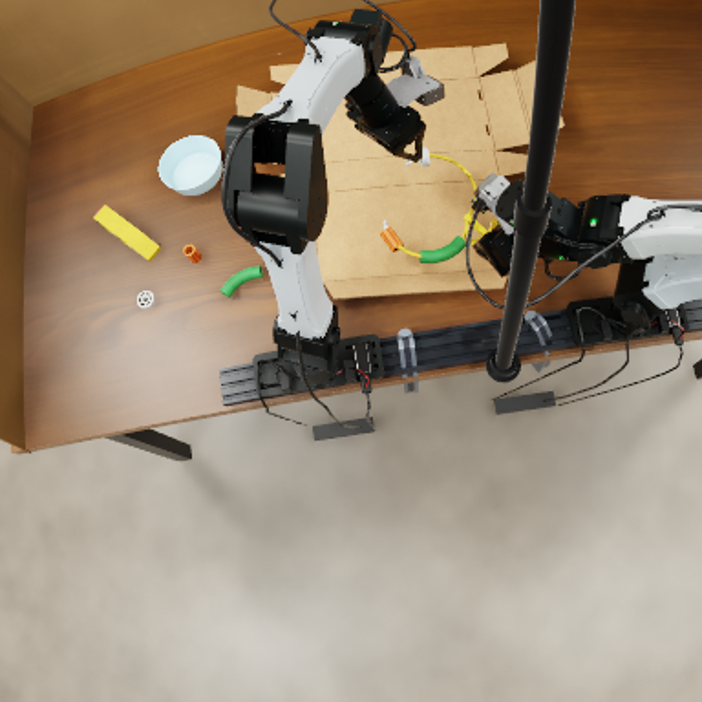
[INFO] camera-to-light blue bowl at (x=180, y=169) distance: 116 cm
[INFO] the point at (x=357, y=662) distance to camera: 157 cm
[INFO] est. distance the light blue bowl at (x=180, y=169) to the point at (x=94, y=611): 132 cm
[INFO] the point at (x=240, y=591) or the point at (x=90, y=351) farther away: the point at (x=240, y=591)
